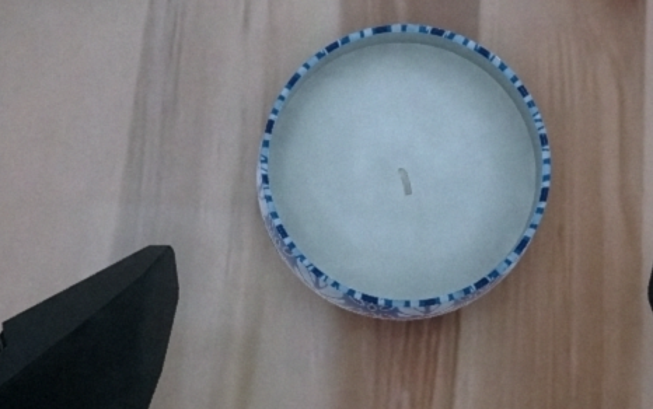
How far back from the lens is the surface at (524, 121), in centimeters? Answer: approx. 13.9 centimeters
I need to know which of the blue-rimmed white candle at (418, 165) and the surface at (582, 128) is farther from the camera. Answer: the surface at (582, 128)
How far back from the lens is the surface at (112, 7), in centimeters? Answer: approx. 17.7 centimeters
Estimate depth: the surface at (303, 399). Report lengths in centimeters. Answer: approx. 16.1 centimeters
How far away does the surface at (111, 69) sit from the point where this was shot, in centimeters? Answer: approx. 17.4 centimeters
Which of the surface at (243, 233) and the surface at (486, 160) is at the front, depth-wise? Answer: the surface at (486, 160)
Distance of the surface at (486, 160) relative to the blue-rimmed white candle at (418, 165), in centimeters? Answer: approx. 1.4 centimeters
